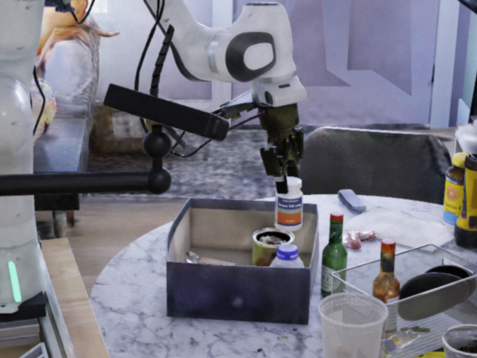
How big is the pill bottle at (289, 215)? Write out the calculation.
Actual size ≈ 8.3 cm
Edges: (289, 190), (289, 231)
Size in pixels = 231 − 190 = 41 px
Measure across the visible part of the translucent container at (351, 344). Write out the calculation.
Actual size ≈ 9.6 cm
Edges: (322, 342), (380, 342)
Size in pixels = 380 − 322 = 58 px
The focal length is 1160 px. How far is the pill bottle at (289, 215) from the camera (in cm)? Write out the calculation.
Distance from the camera = focal length × actual size ÷ size in pixels = 1160 × 8.3 ÷ 41 = 234.8 cm
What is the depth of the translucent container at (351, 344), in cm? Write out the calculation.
Distance from the camera = focal length × actual size ÷ size in pixels = 1160 × 9.6 ÷ 58 = 192.0 cm
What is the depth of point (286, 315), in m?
2.146
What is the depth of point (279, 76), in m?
2.094
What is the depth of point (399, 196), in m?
3.080
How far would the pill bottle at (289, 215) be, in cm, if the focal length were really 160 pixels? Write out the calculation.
Distance from the camera = focal length × actual size ÷ size in pixels = 160 × 8.3 ÷ 41 = 32.4 cm
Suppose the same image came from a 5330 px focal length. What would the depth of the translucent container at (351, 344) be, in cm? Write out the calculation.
Distance from the camera = focal length × actual size ÷ size in pixels = 5330 × 9.6 ÷ 58 = 882.2 cm
